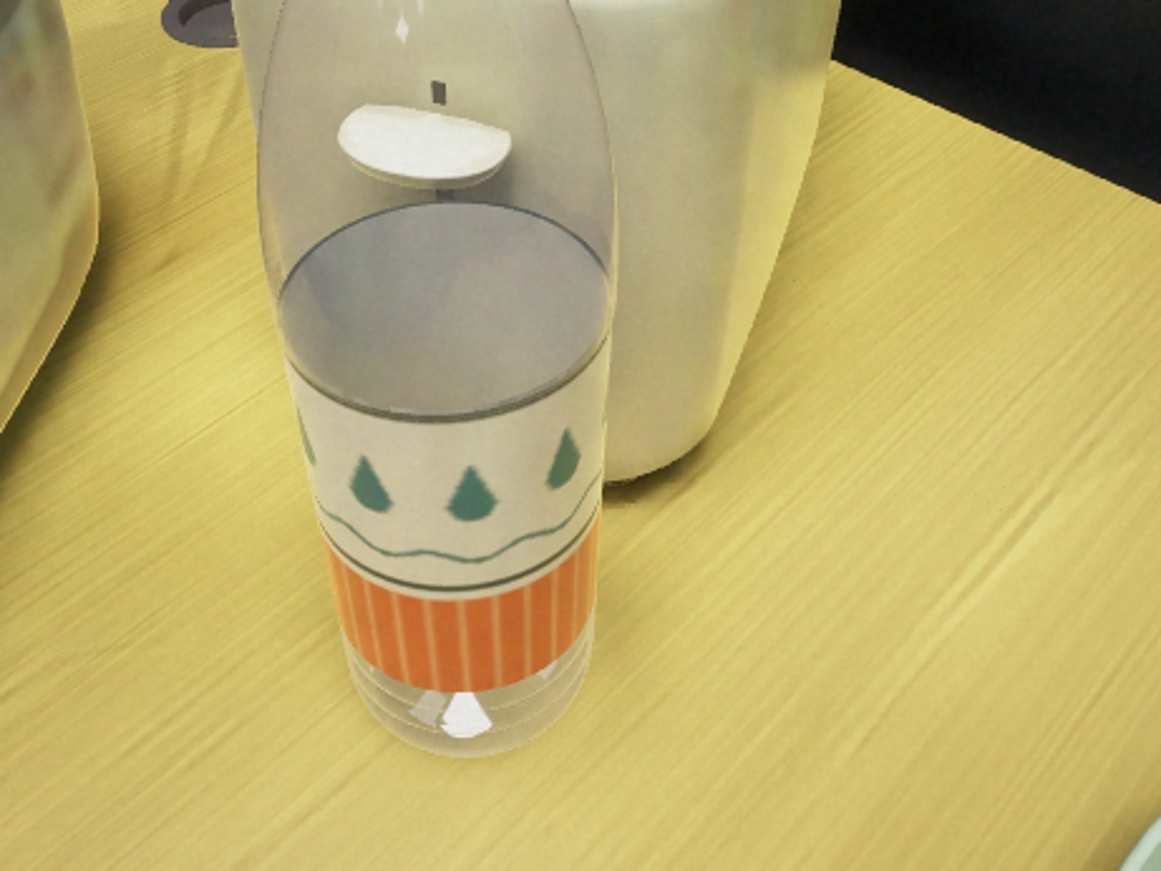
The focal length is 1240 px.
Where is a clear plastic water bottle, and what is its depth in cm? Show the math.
Position in the image: (409, 406)
Edges: (285, 365), (608, 365)
Span in pixels = 608 − 285 = 323 px
Real span ≈ 5.8 cm
Distance from the camera = focal length × real span ÷ span in pixels = 1240 × 5.8 ÷ 323 = 22.3 cm
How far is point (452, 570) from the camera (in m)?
0.241
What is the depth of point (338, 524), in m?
0.245
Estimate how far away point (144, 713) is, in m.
0.314
